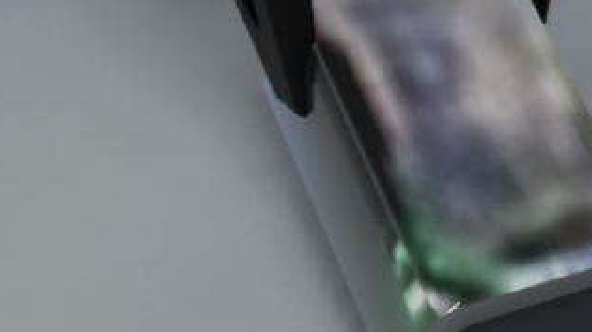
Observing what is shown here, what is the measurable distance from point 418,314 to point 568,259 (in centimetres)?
2.3

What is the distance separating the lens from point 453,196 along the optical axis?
35.8 centimetres

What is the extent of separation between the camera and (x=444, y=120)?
1.198ft

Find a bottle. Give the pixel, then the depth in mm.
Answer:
(412, 100), 367 mm

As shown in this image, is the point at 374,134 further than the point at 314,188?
No

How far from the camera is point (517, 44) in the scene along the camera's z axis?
0.37 metres

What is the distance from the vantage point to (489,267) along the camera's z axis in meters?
0.35

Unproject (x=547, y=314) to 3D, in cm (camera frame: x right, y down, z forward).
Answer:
(3.6, 2.1, 35.2)

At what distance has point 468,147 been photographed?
0.36 metres

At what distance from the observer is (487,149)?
363 millimetres

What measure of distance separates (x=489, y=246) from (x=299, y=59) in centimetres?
4.5

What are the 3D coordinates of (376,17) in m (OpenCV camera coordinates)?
(0.012, -0.023, 0.375)

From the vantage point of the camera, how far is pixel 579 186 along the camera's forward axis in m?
0.36

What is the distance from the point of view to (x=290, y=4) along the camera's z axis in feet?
1.21

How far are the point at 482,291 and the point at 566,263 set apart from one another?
1.3cm

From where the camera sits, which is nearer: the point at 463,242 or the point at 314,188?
the point at 463,242
